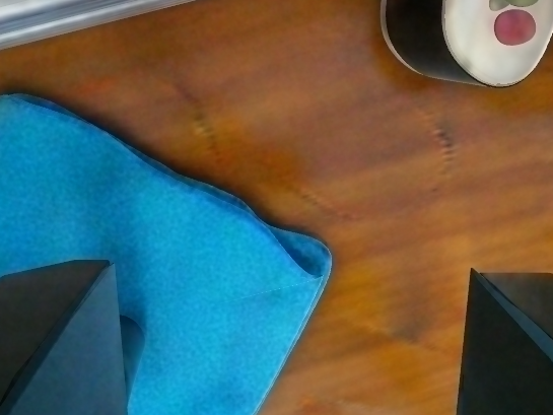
**depth of the spot at column 249, row 41
Answer in m. No need to be exact. Number only.**
0.16

**depth of the spot at column 534, row 158
Answer in m. No need to be exact. Number only.**
0.18

**depth of the spot at column 446, row 356
Answer in m. No need to be exact. Number only.**
0.19

**depth of the spot at column 348, row 93
Answer in m. No need to be exact. Number only.**
0.17

**depth of the spot at column 396, row 7
Answer in m. No need to be exact. Number only.**
0.16

**depth of the spot at column 128, row 222
Answer in m. No need to be exact. Number only.**
0.16

